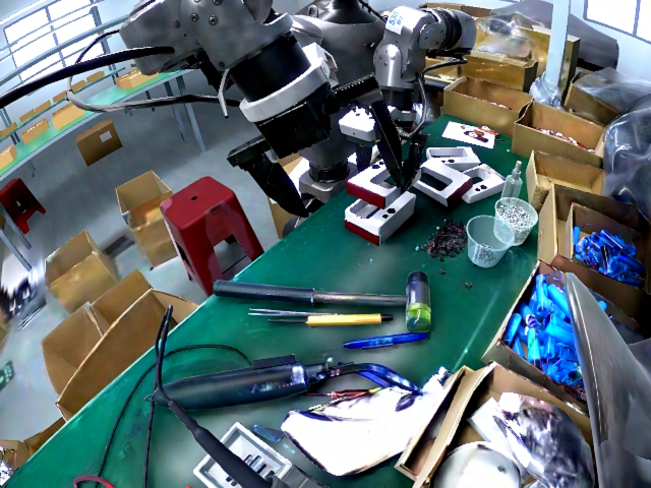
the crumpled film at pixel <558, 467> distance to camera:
6.9 inches
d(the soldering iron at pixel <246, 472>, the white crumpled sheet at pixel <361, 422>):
5.0 inches
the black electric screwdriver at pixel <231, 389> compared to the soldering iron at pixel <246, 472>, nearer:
the soldering iron
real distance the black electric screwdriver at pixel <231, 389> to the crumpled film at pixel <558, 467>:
12.6 inches
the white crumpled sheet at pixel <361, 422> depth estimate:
11.2 inches
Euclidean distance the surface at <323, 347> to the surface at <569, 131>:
31.9 inches
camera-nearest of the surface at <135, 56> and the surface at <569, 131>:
the surface at <135, 56>
